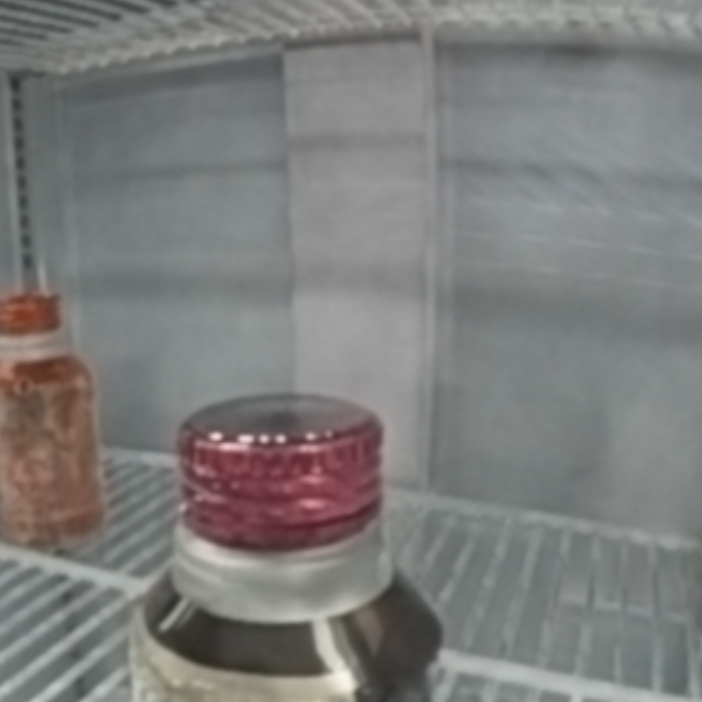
1. Camera-to-pixel (348,634) range?
about 4.8 inches
2. How far apart are pixel (392,642) and pixel (233,624) in real space, point to point?
about 1.1 inches
3. Estimate the real-world distance between pixel (55,309) and pixel (348,634).
about 10.9 inches
4. Of the two, pixel (233,419) and pixel (55,309), which one is farther back?
pixel (55,309)
5. Taking 20 inches as the threshold, is pixel (55,512) beyond it from the camera?
no
6. distance camera pixel (346,529)
about 4.9 inches
